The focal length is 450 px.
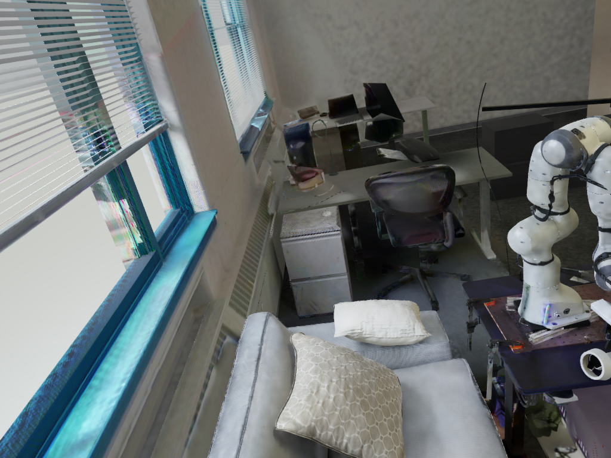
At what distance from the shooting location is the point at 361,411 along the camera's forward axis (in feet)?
4.934

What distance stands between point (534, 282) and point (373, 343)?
2.472 feet

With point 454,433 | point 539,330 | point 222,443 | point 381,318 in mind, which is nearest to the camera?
point 222,443

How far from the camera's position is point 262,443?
4.432 ft

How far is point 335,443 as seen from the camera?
1416mm

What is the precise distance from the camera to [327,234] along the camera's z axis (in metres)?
2.793

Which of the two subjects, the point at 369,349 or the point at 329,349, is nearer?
the point at 329,349

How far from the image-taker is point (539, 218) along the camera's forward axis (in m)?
1.314

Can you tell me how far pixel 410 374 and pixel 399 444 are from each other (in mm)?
439

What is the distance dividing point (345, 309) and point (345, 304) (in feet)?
0.199

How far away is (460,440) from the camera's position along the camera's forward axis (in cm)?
161.2

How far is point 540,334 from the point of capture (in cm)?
151.0

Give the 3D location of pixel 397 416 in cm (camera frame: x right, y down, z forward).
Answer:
(32.9, 67.0, 160.8)

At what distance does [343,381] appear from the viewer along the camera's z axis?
155.2 cm

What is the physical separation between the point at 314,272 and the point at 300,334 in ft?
3.691

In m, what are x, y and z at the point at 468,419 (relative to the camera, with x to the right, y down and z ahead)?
(0.611, 0.714, 1.687)

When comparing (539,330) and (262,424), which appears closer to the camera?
(262,424)
